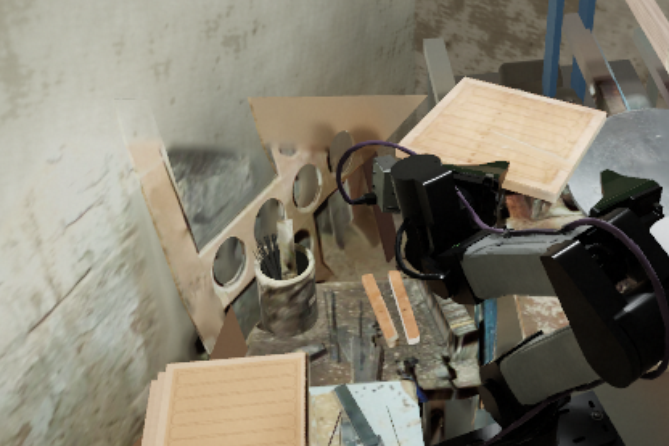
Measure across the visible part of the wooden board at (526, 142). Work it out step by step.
True size ≈ 22.2 cm
Edge pixels: (427, 113), (581, 158)
Size in the image = √((581 − 427)² + (158 − 113)²) = 160 px
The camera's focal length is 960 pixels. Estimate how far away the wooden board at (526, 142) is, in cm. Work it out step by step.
Distance from the camera = focal length × true size ÷ size in the image = 960 × 22.2 ÷ 160 = 133.2 cm
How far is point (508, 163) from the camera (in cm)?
120.2
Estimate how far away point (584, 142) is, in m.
1.27
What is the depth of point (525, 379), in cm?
96.3
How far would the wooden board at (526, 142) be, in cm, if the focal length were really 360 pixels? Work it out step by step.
Distance from the camera = focal length × true size ÷ size in the image = 360 × 22.2 ÷ 160 = 50.0 cm
